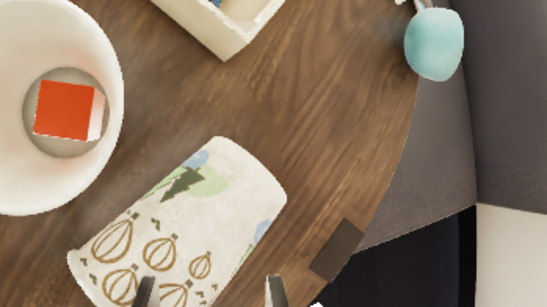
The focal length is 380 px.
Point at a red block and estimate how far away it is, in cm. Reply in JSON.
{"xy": [85, 118], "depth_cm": 18.1}
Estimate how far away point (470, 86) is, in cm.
106.0
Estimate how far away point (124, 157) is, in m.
0.251
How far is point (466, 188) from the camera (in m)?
1.093
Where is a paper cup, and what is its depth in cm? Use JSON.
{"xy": [39, 173], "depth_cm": 18.8}
